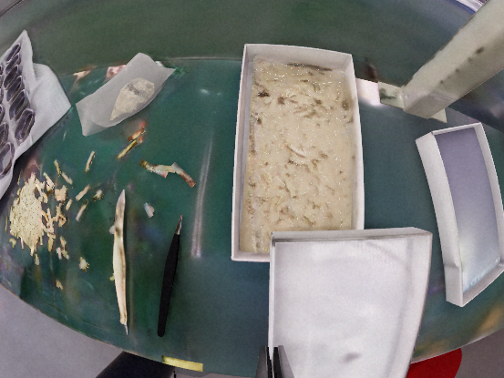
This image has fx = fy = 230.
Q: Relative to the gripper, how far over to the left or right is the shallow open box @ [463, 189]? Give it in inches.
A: Right: 9.1 in
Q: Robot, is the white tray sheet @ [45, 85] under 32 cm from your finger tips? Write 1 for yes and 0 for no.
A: 0
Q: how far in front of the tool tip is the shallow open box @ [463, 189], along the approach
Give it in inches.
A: 1.8 in
